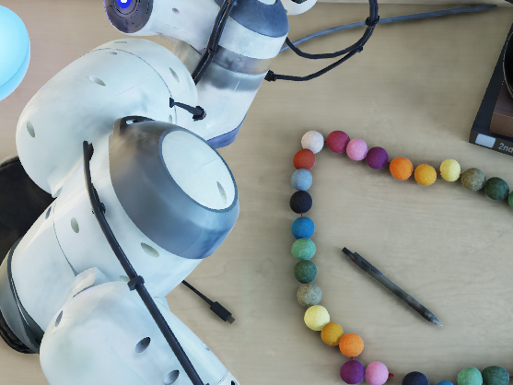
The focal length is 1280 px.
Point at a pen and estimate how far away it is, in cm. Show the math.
Pixel: (365, 268)
Edge pixels: (343, 248), (441, 326)
Apparent size = sqrt((441 - 343)**2 + (326 - 248)**2) = 125 px
Physical size ~ 14.3 cm
Depth = focal length * physical size / apparent size = 1280 * 14.3 / 125 = 146.4 cm
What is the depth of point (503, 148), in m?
1.50
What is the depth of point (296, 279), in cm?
147.8
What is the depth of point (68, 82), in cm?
99.1
